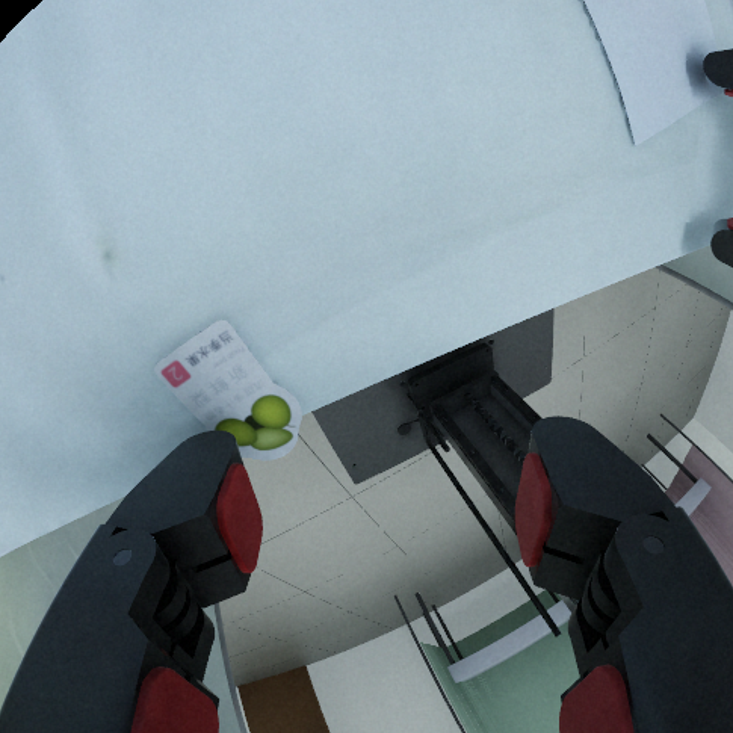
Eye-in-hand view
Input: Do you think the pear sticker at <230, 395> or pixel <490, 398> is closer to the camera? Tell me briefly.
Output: The closer one is the pear sticker at <230, 395>.
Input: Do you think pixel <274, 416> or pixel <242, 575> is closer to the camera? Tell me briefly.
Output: The closer one is pixel <242, 575>.
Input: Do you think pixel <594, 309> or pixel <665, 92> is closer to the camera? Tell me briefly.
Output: The closer one is pixel <665, 92>.
